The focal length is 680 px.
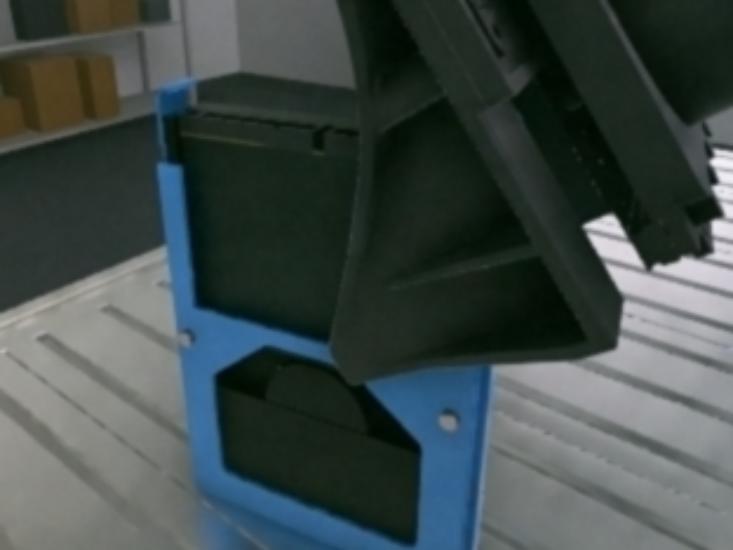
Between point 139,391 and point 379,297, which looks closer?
point 379,297

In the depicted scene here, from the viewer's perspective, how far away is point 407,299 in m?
0.168

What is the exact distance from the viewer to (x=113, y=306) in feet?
1.282

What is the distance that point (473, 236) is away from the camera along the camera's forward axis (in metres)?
0.152

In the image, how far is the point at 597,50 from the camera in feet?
0.405

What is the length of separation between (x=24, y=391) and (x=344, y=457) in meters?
0.180

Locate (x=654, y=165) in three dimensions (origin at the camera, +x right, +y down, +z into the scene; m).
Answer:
(0.052, -0.021, 0.129)

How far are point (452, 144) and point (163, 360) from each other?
0.245 metres

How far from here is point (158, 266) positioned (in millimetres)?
453

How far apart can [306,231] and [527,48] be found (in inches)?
3.26

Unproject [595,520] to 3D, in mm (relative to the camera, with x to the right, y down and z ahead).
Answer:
(82, 89, 263)

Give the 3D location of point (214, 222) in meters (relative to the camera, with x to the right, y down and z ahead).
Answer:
(-0.050, -0.017, 0.213)

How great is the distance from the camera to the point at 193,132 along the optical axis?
201 mm

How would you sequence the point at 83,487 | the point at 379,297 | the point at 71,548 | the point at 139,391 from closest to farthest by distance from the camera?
1. the point at 379,297
2. the point at 71,548
3. the point at 83,487
4. the point at 139,391

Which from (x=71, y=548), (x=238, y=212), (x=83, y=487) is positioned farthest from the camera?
(x=83, y=487)

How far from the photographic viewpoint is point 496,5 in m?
0.140

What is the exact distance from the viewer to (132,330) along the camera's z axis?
1.207ft

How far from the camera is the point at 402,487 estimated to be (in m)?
0.224

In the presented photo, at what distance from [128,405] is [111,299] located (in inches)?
4.17

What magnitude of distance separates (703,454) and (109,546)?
23.7 centimetres

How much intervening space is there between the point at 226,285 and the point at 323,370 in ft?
0.139

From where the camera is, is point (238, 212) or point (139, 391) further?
point (139, 391)

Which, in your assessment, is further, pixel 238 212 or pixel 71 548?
pixel 71 548
